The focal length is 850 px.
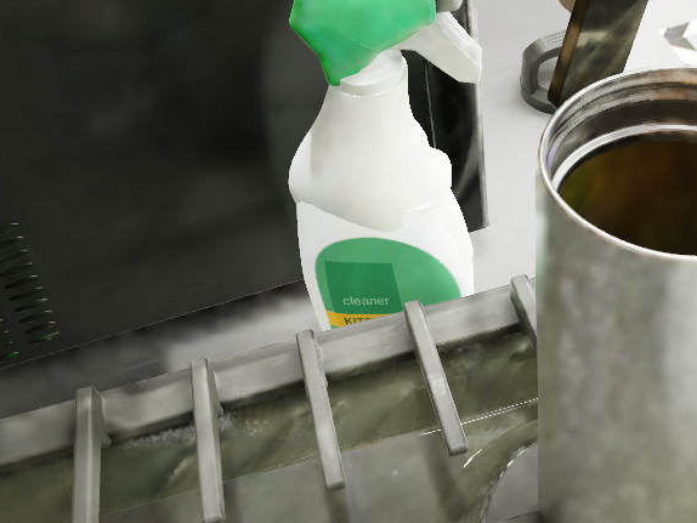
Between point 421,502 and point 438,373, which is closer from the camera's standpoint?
point 438,373

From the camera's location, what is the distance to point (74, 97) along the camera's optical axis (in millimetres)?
429

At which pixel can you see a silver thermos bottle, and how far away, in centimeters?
[669,330], 20.9 centimeters

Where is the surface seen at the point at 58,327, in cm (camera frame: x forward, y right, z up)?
(54.4, -18.0, -4.1)

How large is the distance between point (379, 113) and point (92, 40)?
142mm

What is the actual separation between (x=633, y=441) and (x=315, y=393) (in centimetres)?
19.4

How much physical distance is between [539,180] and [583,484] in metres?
0.126

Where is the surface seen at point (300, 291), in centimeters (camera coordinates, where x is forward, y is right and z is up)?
(59.4, -3.3, -2.1)

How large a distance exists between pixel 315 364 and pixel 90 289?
17.4 cm

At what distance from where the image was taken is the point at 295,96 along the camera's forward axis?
1.508 ft

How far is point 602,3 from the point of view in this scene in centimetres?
22.8

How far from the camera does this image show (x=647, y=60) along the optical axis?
6.564 ft

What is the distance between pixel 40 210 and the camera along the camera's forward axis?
1.559 ft

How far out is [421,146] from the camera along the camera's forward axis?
16.26 inches

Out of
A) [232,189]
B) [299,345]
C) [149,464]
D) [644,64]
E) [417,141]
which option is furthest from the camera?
[644,64]

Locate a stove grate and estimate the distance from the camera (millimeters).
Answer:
[15,444], 452 millimeters

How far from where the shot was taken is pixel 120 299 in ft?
1.771

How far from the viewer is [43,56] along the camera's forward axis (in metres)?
0.409

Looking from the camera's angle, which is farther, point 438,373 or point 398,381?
point 398,381
